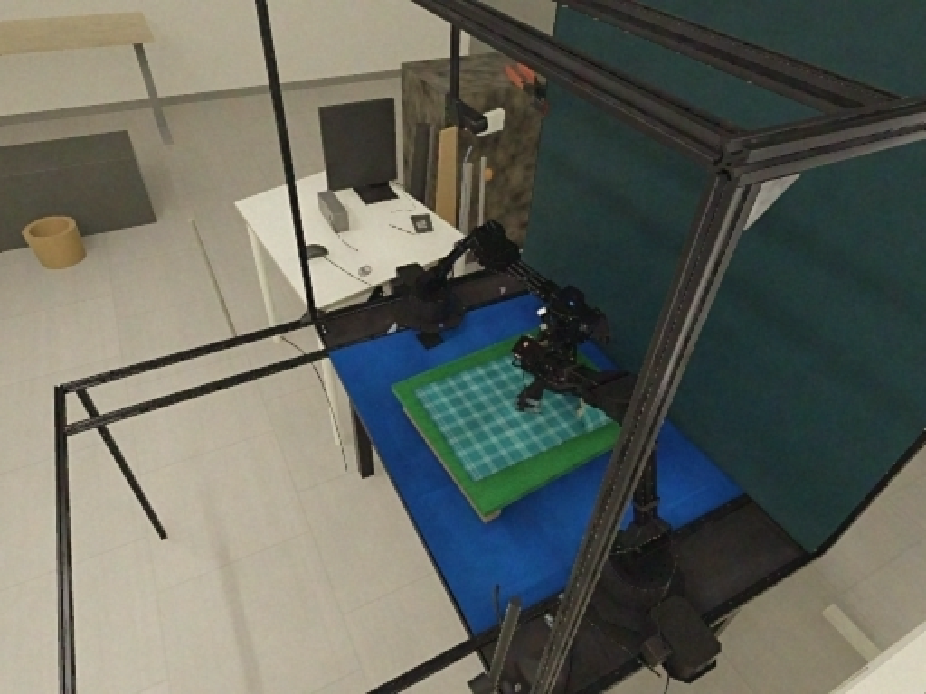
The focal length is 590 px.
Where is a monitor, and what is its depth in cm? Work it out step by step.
Position in the image: (371, 150)
Edge pixels: (355, 101), (367, 204)
Size in the image = sqrt((367 - 355)**2 + (204 - 101)**2) = 104 px
Actual size ~ 38.1 cm
Depth = focal length * actual size / size in the image = 590 * 38.1 / 104 = 216.1 cm
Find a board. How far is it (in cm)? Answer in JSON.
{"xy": [487, 490], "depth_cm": 123.4}
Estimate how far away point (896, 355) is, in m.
0.983
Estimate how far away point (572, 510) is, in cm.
130.7
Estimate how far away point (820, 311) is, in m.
1.082
